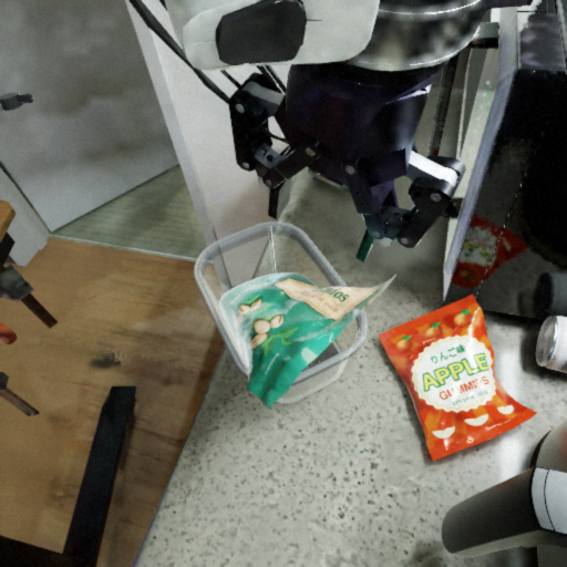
I'm checking: the red packet at (462,408) further than 30 cm from the camera?
A. No
B. Yes
B. Yes
Distance of pixel (327,546) relative to the green packet at (290,309)?
A. 20 cm
B. 74 cm
C. 48 cm
D. 31 cm
A. 20 cm
Between pixel (373,224) and the green packet at (290,309), how much farther out is the latter?
A. 19 cm
B. 12 cm
B. 12 cm
Distance of pixel (155,219) from the lens?
A. 194 cm
B. 133 cm
C. 283 cm
D. 413 cm
A. 194 cm
Can you tell how far pixel (230,437) is from the camera?
A. 44 cm
B. 23 cm
C. 12 cm
A. 44 cm
Pixel (415,514) is how far from the camera?
A. 20 cm
B. 5 cm
C. 39 cm
D. 10 cm
C. 39 cm
Pixel (132,52) is less than 80 cm from camera, true?
A. Yes
B. No
B. No
